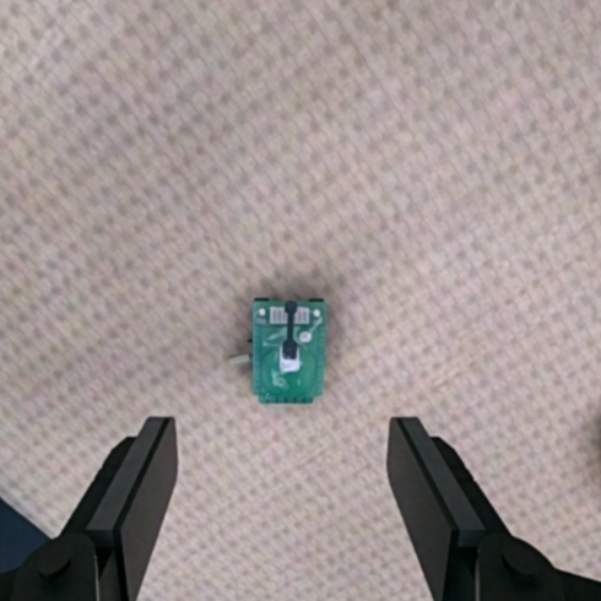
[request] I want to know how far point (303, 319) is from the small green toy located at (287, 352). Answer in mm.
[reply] Around 17 mm
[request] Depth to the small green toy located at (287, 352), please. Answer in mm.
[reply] Around 166 mm
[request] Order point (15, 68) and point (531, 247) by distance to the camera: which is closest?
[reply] Point (15, 68)
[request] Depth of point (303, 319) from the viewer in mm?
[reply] Around 173 mm
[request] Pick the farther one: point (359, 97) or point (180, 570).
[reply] Point (180, 570)
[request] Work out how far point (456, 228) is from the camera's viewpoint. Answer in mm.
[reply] Around 183 mm
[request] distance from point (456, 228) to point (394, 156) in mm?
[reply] Around 47 mm
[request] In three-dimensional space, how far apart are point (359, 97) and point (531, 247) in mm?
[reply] Around 111 mm
